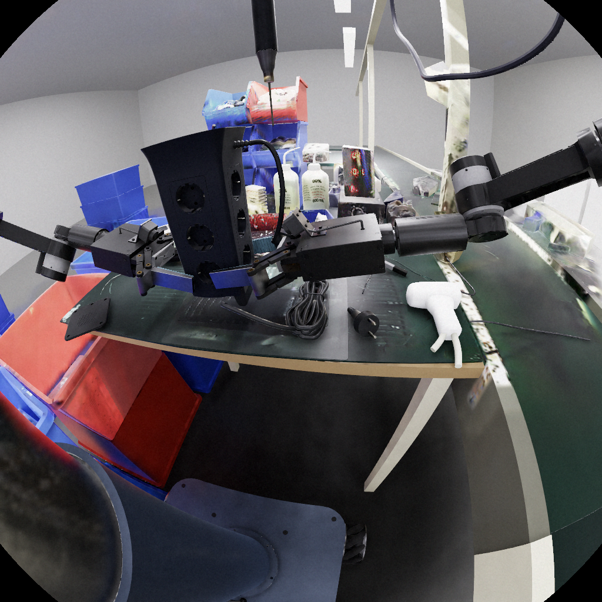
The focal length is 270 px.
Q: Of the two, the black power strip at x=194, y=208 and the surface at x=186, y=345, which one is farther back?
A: surface at x=186, y=345
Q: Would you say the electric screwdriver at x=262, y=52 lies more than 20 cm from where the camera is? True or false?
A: true
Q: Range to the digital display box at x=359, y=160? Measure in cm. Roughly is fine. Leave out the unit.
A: 61
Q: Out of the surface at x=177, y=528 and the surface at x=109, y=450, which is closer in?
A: surface at x=177, y=528
